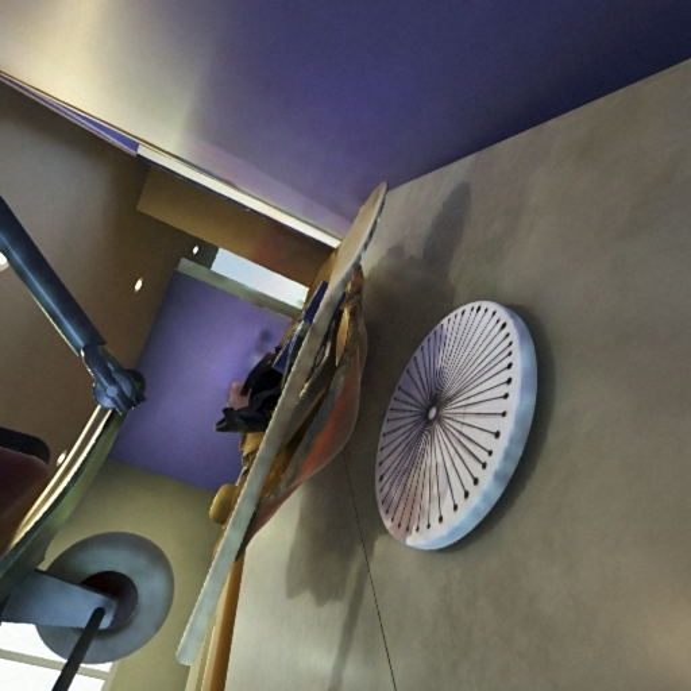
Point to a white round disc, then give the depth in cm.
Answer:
(479, 396), 14.8 cm

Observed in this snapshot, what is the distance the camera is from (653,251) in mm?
114

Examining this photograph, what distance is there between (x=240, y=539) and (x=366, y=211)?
0.229 meters

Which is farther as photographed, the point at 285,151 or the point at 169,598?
the point at 285,151

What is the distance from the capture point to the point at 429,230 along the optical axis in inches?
12.24

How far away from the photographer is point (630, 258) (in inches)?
4.73

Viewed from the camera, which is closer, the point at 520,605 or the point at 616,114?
the point at 520,605

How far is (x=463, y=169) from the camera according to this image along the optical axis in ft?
0.965

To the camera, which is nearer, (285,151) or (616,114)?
(616,114)

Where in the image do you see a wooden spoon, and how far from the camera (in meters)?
[366, 217], 0.299 meters

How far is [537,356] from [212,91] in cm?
47.6

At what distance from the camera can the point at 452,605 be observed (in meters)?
0.131

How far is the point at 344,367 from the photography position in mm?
188

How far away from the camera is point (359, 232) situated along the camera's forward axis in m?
0.298

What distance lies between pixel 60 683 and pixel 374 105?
0.339 meters

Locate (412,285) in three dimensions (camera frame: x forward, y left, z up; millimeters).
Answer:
(297, -48, 43)

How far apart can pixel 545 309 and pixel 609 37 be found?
4.12 inches

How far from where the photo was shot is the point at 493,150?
25.5 centimetres

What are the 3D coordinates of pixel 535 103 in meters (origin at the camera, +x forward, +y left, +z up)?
(0.214, -0.097, 0.124)
